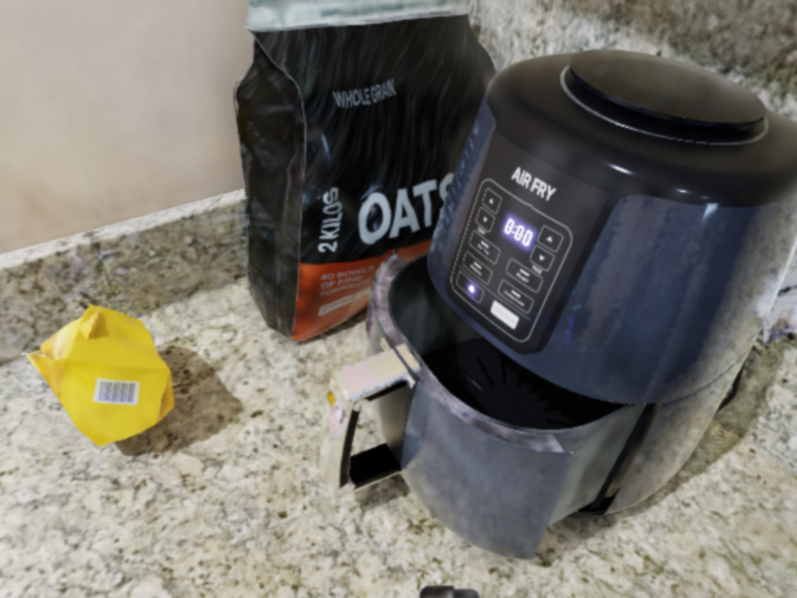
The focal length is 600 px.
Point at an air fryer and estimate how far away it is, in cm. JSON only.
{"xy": [633, 175], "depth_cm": 33.9}
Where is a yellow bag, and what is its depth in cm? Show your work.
Position in the image: (117, 378)
Edges: (71, 322), (148, 428)
Size in pixels = sqrt((148 - 71)^2 + (428 - 322)^2) = 131 px
Physical size ≈ 10.8 cm
Depth = focal length * physical size / size in pixels = 600 * 10.8 / 131 = 49.5 cm
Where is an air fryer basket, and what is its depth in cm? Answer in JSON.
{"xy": [525, 495], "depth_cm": 40.2}
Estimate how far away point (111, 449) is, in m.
0.519
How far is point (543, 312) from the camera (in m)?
0.394
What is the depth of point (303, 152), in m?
0.554
